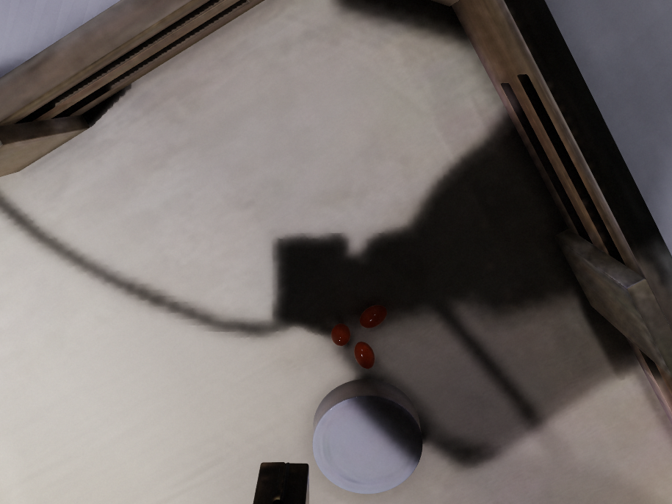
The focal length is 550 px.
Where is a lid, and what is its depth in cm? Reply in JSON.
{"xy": [380, 436], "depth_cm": 19.6}
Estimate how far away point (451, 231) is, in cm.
19.3
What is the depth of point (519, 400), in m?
0.205
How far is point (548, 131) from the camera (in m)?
0.156
